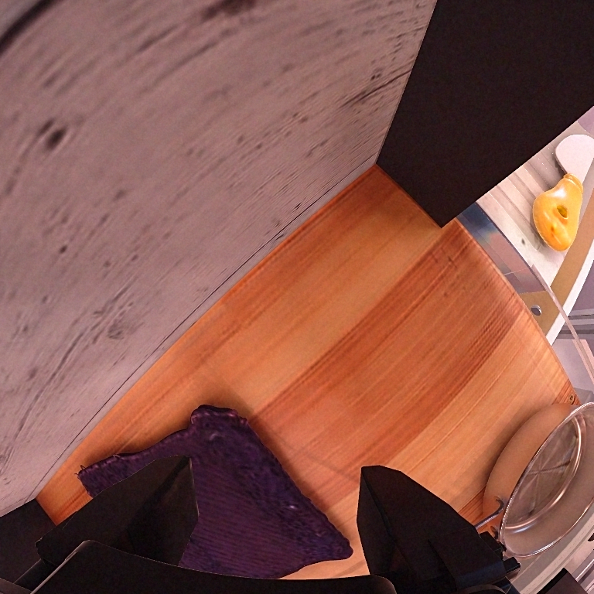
1. Can you tell me which is farther away, the yellow handled knife @ (563, 226) or the surface at (501, 291)? Reply in plain English.
That would be the surface at (501, 291).
2. So how far away from us is the surface at (461, 295) in this picture? Give it in cm. Reply in plain English.
I'd say 12.1 cm.
3. Distance of the yellow handled knife @ (563, 226) relative to the surface at (461, 295)? Give it in cm. Reply in plain English.
Around 6.1 cm.
4. How far away from the viewer does the surface at (318, 259) sit? Give it in cm. Reply in plain English.
About 12.5 cm.
5. Does the surface at (273, 318) appear deeper in the image than the surface at (2, 157)? Write 1 for yes and 0 for no.
1
